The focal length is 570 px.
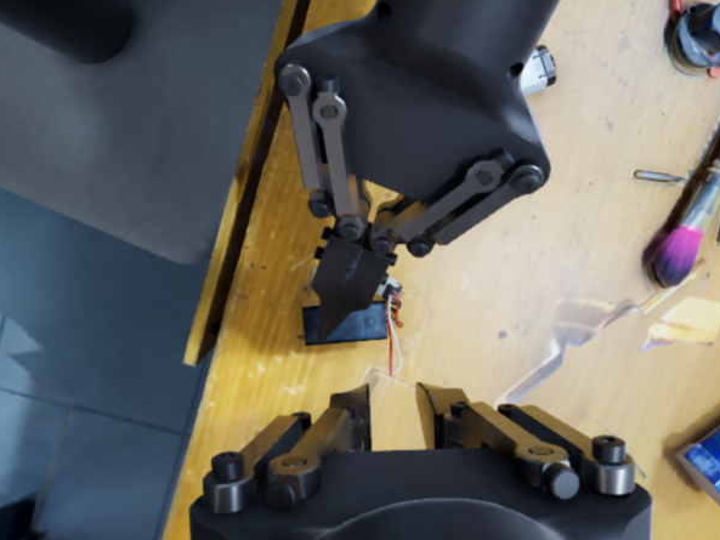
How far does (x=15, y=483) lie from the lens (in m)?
1.202

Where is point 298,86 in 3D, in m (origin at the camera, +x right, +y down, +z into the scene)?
(-0.018, -0.053, 0.166)

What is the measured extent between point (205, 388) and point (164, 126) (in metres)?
0.674

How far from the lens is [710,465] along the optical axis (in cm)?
27.6

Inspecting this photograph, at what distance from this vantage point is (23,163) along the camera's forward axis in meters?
0.869

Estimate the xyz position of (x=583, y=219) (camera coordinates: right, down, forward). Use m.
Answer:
(0.115, -0.026, 0.286)

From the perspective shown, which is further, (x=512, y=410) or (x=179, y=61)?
(x=179, y=61)

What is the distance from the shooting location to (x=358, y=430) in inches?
6.29

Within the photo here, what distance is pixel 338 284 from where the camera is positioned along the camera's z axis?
21.9 cm

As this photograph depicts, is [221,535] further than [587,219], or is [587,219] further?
[587,219]

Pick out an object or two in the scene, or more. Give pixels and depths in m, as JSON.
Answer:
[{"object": "black motor mount", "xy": [714, 34], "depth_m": 0.255}]

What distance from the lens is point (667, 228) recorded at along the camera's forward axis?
0.288 meters

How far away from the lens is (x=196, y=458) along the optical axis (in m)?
0.296

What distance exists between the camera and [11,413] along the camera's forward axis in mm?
1184

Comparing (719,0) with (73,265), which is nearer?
(719,0)

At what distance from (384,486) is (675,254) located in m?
0.226

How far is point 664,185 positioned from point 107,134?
80.5 centimetres

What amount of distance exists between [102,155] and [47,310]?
0.450m
